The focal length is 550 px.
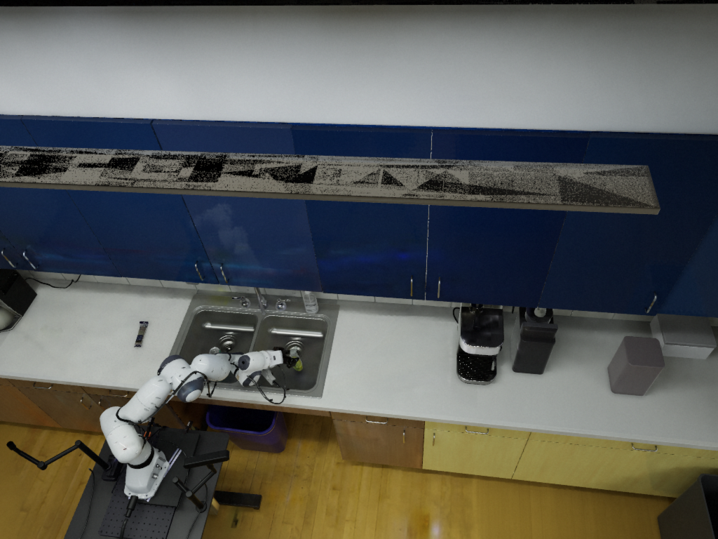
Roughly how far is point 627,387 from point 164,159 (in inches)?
89.26

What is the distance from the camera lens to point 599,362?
104.67 inches

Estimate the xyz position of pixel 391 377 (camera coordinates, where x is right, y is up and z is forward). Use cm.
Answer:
(15.8, -52.6, 268.3)

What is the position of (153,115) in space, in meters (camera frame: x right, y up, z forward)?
(-0.656, 0.490, 1.759)

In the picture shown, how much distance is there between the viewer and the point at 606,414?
2493 mm

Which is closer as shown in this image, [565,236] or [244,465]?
[565,236]

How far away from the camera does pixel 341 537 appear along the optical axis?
3.040m

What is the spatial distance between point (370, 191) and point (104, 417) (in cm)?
181.1

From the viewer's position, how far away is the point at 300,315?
2961mm

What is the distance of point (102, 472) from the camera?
8.365 ft

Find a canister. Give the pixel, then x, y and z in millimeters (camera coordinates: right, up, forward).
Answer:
[634, 374], at (1199, -456, 2400)

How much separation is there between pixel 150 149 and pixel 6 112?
493 millimetres

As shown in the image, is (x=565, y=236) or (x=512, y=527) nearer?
(x=565, y=236)

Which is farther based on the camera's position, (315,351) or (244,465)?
(244,465)

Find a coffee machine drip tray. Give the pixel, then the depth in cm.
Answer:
[475,372], 262.6 cm

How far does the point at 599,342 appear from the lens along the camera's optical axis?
272.6cm

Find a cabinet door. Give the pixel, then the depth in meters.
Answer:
(460,452), 2.877 meters

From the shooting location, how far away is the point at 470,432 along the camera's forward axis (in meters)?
2.604

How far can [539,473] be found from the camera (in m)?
2.950

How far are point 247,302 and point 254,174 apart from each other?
2041 mm
